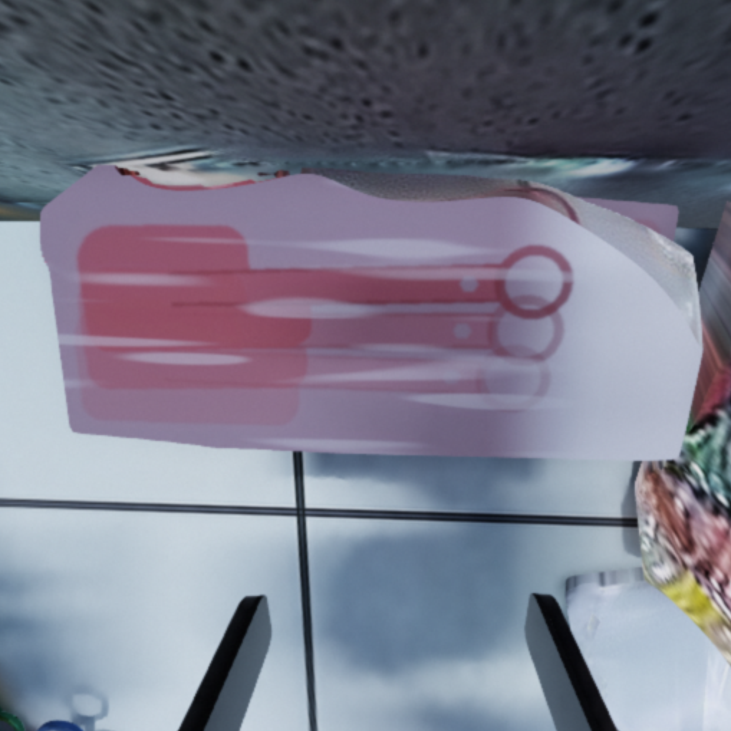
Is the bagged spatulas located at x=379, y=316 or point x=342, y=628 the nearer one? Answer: The bagged spatulas located at x=379, y=316.
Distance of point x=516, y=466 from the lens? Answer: About 0.155 meters.
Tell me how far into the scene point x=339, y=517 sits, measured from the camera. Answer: About 0.185 meters.
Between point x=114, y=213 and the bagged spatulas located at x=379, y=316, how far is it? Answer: About 0.122 meters.
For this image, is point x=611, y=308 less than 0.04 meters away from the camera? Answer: No.
